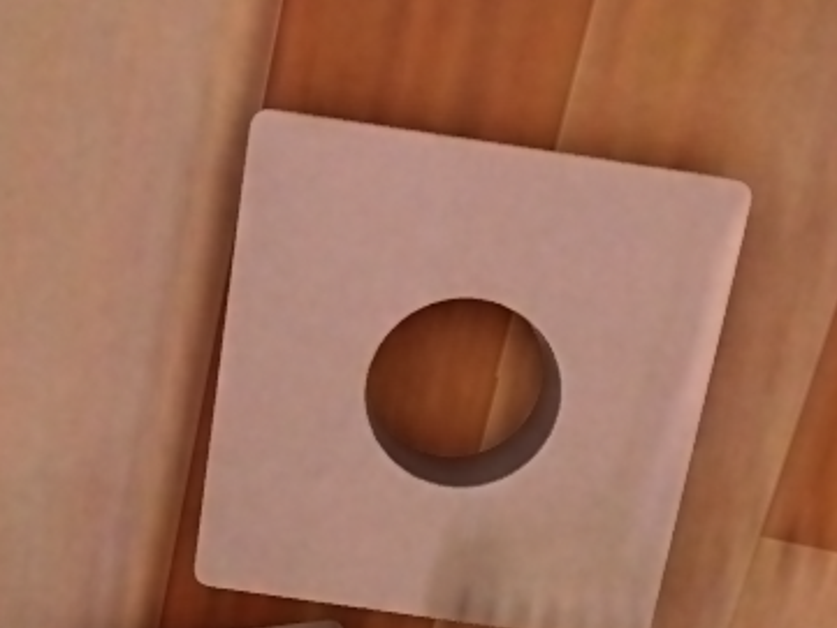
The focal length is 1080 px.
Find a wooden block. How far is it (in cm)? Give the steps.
Location: (300, 453)
Edge pixels: (222, 345), (702, 413)
Size in the image = sqrt((702 - 222)^2 + (413 - 345)^2) = 485 px
Real size ≈ 4.4 cm
Distance from the camera = focal length * real size / size in the image = 1080 * 4.4 / 485 = 9.8 cm
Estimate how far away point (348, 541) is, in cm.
10.1
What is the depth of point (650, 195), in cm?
9.3
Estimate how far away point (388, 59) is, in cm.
10.0
